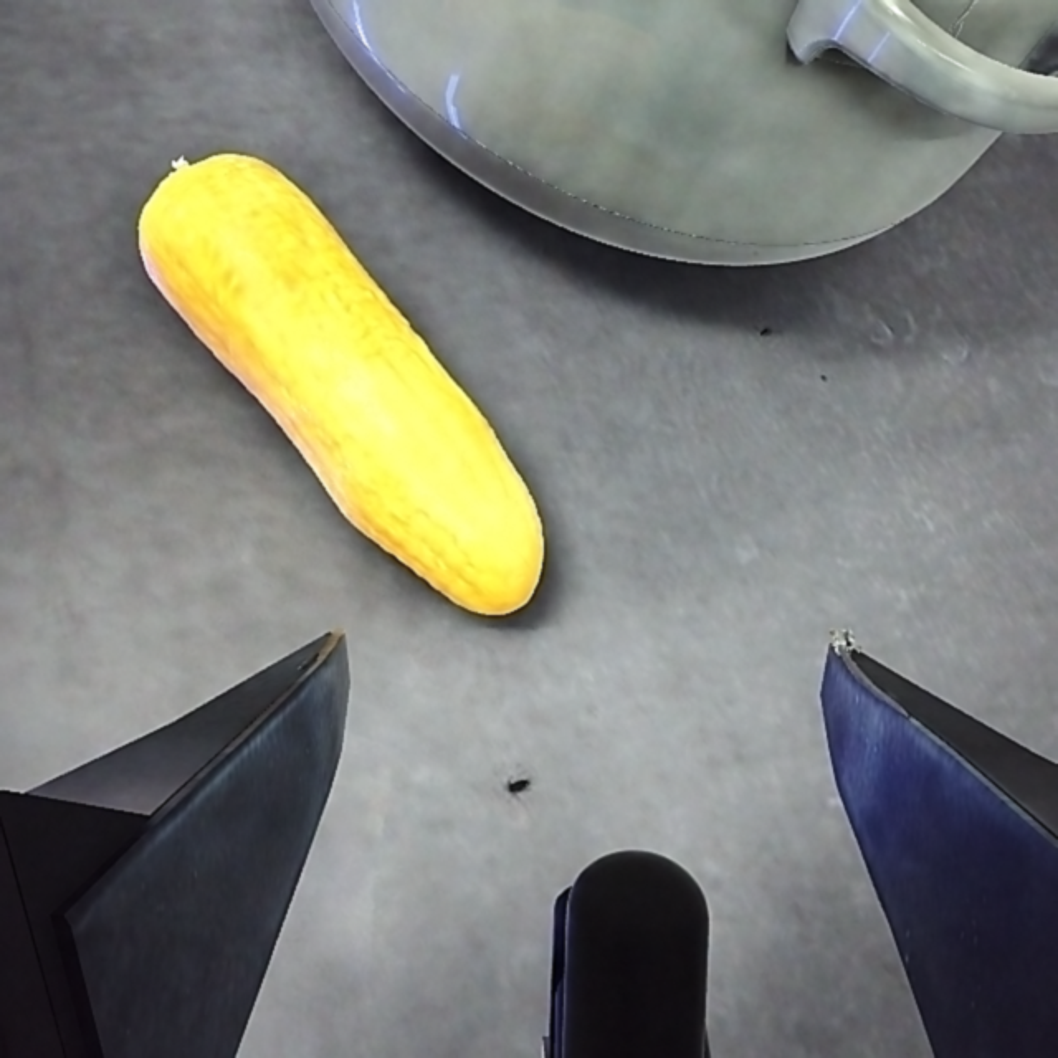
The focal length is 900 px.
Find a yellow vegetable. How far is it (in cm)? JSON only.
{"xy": [420, 478], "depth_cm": 20.0}
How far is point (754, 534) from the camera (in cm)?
26.2
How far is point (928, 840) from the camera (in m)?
0.101
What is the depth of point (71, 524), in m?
0.208
